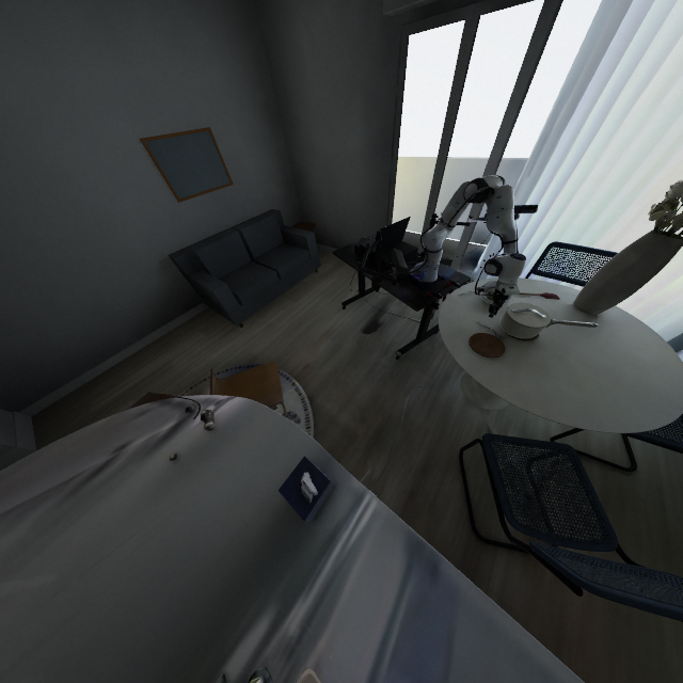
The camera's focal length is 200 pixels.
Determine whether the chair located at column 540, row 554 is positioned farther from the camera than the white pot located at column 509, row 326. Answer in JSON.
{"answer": false}

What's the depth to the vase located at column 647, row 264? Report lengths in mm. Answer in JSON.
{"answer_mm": 976}

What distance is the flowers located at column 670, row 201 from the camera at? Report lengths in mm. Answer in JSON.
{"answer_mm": 868}

